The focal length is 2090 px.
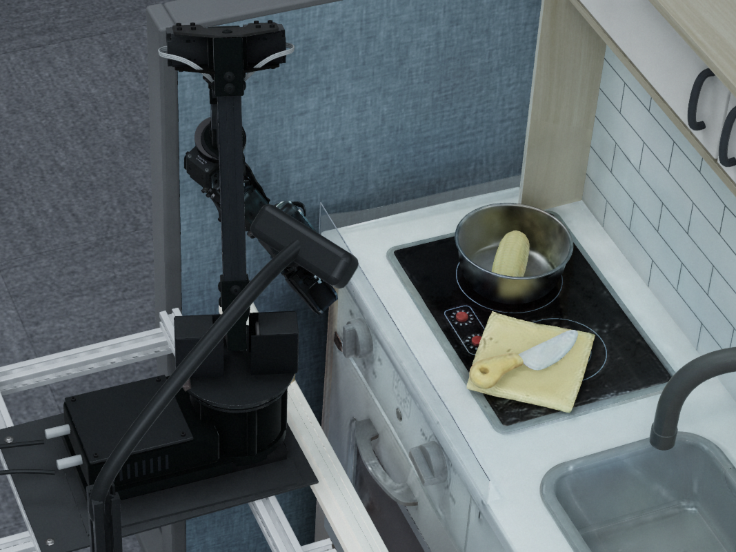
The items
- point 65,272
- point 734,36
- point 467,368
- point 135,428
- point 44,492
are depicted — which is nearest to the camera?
point 135,428

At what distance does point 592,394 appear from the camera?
1988mm

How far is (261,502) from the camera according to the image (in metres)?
1.87

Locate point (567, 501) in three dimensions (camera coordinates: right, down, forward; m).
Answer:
(0.183, 0.207, 1.925)

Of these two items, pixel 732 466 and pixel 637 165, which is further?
pixel 637 165

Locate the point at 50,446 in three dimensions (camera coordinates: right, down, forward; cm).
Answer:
(-29.0, 15.5, 190.3)

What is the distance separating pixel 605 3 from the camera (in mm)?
1918

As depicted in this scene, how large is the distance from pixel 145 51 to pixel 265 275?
6.447ft

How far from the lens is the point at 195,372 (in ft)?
6.04

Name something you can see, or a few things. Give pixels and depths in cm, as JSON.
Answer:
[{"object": "oven knob", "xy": [353, 341], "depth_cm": 211.8}, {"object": "round metallic container", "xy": [542, 235], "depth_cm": 212.3}, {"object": "toy knife", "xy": [561, 343], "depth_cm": 202.6}, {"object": "yellow cloth", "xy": [564, 386], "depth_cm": 198.6}]

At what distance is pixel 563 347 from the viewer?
2.02m

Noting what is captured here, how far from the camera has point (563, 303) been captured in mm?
2082

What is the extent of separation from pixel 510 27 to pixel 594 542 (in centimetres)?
56.6

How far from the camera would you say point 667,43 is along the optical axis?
5.990 ft

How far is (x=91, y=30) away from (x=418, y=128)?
139.8cm

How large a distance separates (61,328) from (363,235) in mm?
918

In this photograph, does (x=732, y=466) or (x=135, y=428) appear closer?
(x=135, y=428)

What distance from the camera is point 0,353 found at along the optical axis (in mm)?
2913
